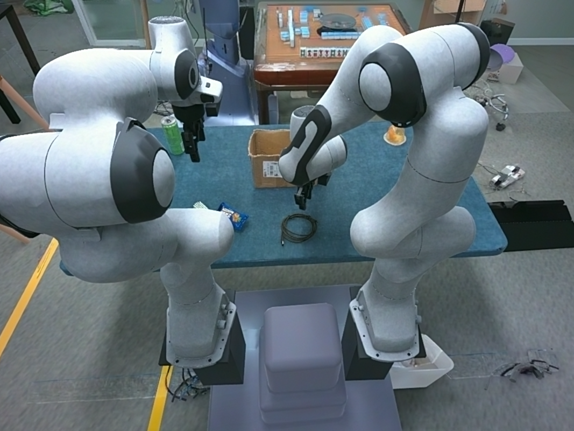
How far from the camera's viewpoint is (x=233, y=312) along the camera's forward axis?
0.985 m

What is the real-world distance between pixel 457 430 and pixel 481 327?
0.505m

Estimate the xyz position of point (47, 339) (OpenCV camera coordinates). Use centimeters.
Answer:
(-113.5, 58.6, 175.9)

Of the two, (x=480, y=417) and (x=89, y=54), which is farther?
(x=480, y=417)

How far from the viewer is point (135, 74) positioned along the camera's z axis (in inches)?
18.95

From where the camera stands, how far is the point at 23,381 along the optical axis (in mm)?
1634

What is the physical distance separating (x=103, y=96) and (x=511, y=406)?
72.94 inches

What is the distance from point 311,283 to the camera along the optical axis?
1.917 meters

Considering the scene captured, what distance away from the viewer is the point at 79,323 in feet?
5.927

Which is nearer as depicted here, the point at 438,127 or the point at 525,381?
the point at 438,127

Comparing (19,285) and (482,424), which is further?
(19,285)

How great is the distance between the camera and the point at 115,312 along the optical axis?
1841 millimetres

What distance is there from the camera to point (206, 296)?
0.871 m

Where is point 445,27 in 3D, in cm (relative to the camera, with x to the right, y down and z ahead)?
(23.5, -27.8, 52.2)

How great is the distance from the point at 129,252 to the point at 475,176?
8.218ft

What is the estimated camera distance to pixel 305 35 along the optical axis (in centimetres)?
217.3

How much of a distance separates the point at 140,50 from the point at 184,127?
0.228 m
